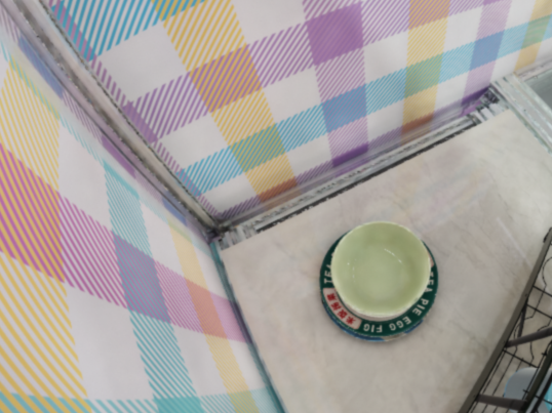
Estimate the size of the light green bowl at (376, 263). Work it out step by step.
Physical span: about 15.6 cm
Edge pixels: (330, 269), (430, 269)
Span in the image = 430 - 330 = 100 px
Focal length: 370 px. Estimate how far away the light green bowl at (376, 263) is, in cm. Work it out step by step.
Depth = focal length * physical span / span in the image = 370 * 15.6 / 100 = 57.7 cm
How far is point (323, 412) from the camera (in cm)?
51.0
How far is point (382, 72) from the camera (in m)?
0.634
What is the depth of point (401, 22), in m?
0.556
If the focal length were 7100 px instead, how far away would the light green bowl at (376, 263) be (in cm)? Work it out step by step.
Depth = focal length * physical span / span in the image = 7100 * 15.6 / 100 = 1107.6 cm
